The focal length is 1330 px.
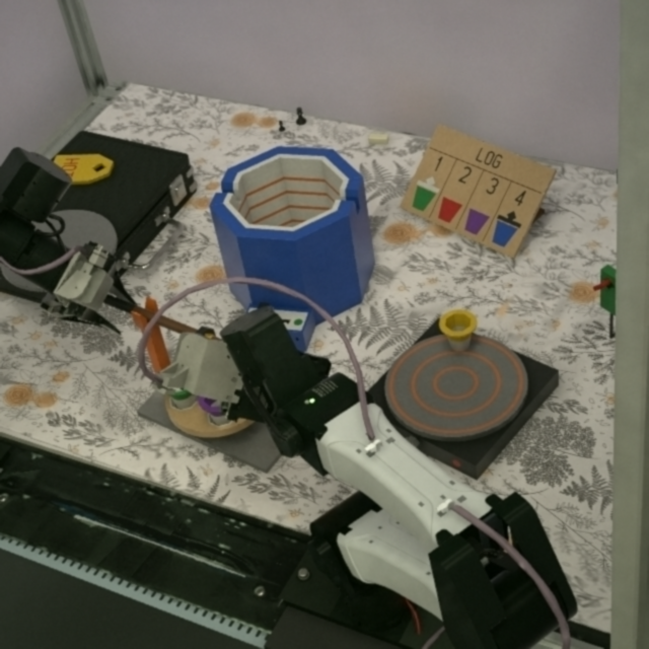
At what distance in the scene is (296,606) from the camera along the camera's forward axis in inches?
54.67

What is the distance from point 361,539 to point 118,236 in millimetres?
726

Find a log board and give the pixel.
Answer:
(453, 181)

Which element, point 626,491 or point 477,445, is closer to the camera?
point 626,491

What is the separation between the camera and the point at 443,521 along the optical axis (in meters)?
1.055

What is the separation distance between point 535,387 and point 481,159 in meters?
0.391

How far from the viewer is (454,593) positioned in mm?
1028

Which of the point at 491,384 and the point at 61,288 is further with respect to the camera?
the point at 491,384

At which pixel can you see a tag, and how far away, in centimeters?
(79,174), 190.8 centimeters

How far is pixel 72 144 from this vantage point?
1977 mm

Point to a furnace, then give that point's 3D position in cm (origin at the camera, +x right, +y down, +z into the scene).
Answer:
(289, 198), at (-4.7, -17.0, 178.3)

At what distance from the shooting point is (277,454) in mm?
1556

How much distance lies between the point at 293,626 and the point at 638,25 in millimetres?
1020

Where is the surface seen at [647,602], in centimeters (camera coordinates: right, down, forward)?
(17.2, 14.8, 70.7)

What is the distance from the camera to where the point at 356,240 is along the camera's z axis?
1.679 m

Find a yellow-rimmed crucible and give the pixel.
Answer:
(458,341)

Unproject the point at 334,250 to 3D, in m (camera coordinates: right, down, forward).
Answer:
(0.012, -0.092, 1.655)

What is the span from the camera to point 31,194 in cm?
147.0

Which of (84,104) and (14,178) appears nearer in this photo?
(14,178)

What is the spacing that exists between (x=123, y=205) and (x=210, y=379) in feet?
1.923

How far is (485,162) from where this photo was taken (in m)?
1.799
